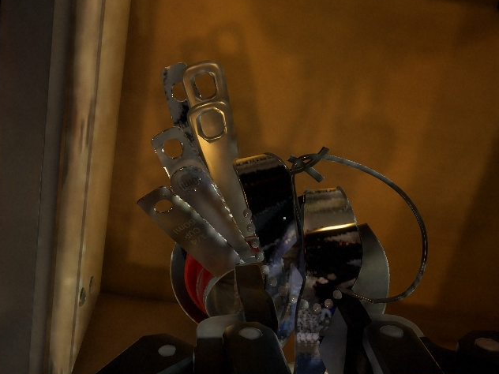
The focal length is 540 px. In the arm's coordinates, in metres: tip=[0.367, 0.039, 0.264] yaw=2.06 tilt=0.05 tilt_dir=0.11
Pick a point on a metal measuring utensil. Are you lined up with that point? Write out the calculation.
Metal measuring utensil: at (211, 67)
Where the gripper would land: (240, 157)
Error right in the picture: about -0.020 m
Error up in the picture: about 0.057 m
Picture right, in the arm's axes = (cos(yaw), sin(yaw)) = (cos(2.06), sin(2.06)) = (-0.470, 0.883)
Picture up, in the arm's axes = (-sin(yaw), cos(yaw)) = (-0.883, -0.470)
Move = error right * picture right + error up * picture up = -0.020 * (-0.470, 0.883) + 0.057 * (-0.883, -0.470) = (-0.041, -0.044) m
Target = tip + move = (0.367, 0.039) + (-0.041, -0.044) = (0.326, -0.005) m
Length of the move = sqrt((-0.041)^2 + (-0.044)^2) = 0.060 m
Lined up (within 0.02 m)? 0.060 >= 0.02, so no
